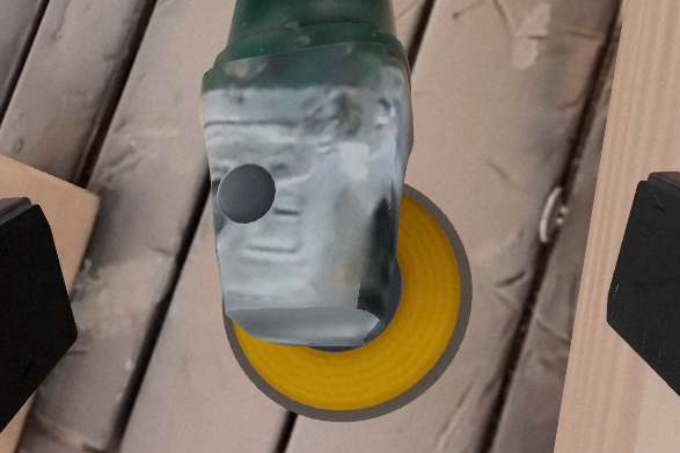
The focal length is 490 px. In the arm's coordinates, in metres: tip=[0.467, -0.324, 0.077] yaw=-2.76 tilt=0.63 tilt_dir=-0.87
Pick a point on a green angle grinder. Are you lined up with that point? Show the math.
Green angle grinder: pixel (304, 261)
Where the gripper would land, going straight down: (404, 310)
Gap right in the image ~ -0.022 m
Gap up in the image ~ 0.011 m
Image right, in the arm's axes = (cos(yaw), sin(yaw)) = (cos(-2.76), sin(-2.76)) = (-0.928, -0.372)
Image up, in the arm's axes = (-sin(yaw), cos(yaw)) = (0.372, -0.928)
Move = gap right * image right + gap up * image up = -0.022 * (-0.928, -0.372) + 0.011 * (0.372, -0.928) = (0.025, -0.002) m
Target = tip + move = (0.467, -0.324) + (0.025, -0.002) = (0.492, -0.326) m
Distance to move = sqrt(0.025**2 + (-0.002)**2) = 0.025 m
Lined up (within 0.02 m)? 0.025 >= 0.02, so no
